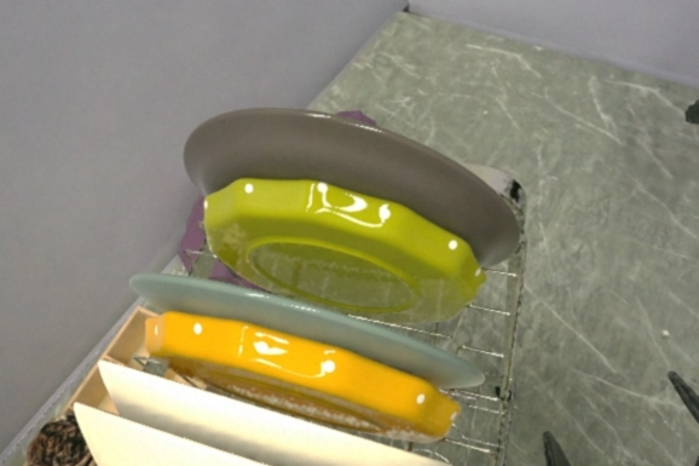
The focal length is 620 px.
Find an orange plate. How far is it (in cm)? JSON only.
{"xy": [261, 360], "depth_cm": 29.8}
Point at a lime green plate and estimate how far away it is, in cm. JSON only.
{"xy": [344, 263], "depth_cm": 39.1}
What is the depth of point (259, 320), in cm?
29.8
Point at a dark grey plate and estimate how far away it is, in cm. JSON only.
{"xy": [444, 182], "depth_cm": 33.2}
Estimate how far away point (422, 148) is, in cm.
31.9
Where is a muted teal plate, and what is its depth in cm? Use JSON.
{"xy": [333, 322], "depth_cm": 28.1}
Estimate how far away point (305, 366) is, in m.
0.295
